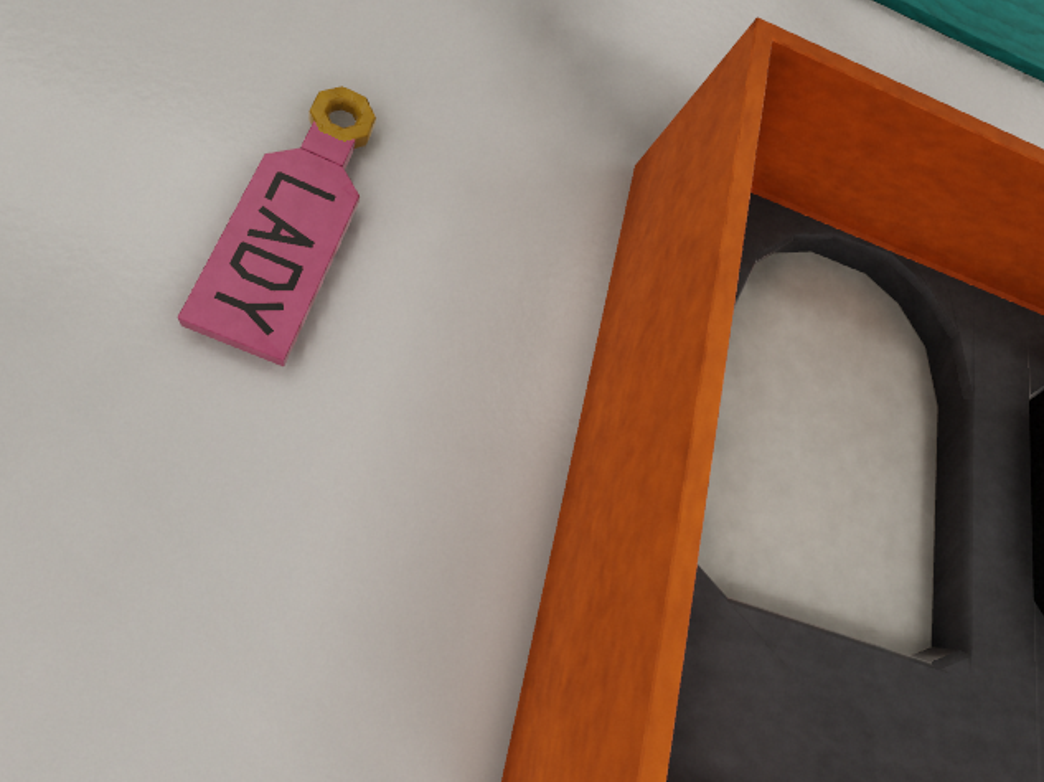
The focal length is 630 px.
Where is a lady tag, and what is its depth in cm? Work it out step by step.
Pixel: (274, 266)
Opposite edges: (241, 196), (341, 242)
Span in pixels = √((341 - 241)² + (242 - 196)²) = 110 px
True span ≈ 2.2 cm
Distance from the camera = focal length · true span / span in pixels = 630 · 2.2 / 110 = 12.6 cm
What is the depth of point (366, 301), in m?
0.136
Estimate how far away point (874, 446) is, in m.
0.150
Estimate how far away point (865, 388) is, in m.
0.154
